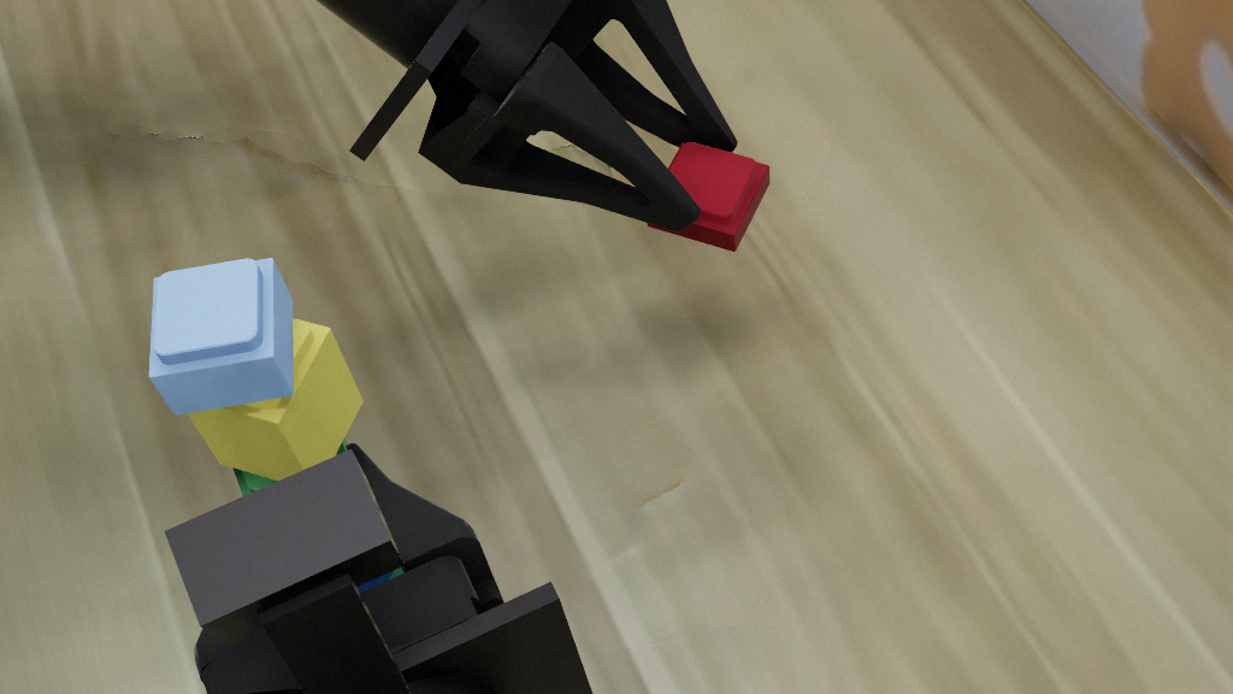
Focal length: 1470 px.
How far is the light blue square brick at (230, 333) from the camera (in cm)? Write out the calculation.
True size ~ 3.8 cm
Edges: (150, 347), (292, 323)
Apparent size = sqrt((292 - 150)**2 + (347 - 323)**2) = 144 px
Distance = focal length * true size / apparent size = 1470 * 3.8 / 144 = 38.8 cm
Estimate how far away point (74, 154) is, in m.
0.672
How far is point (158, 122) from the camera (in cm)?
67.9
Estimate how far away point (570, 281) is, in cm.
60.7
